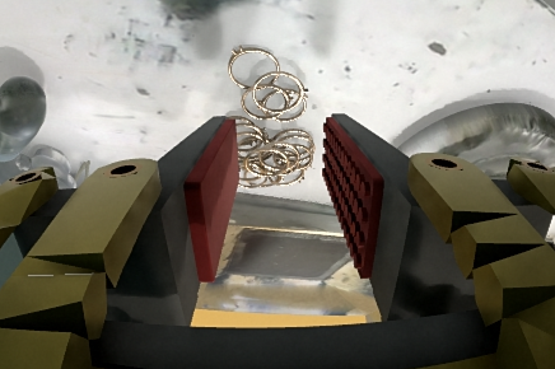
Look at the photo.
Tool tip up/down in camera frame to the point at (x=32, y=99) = up
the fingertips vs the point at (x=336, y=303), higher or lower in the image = higher
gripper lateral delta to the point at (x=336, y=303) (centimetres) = 9.2 to the right
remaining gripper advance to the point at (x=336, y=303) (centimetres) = 26.7
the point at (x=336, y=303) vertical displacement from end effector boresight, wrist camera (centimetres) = 31.2 down
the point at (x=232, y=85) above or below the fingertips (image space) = above
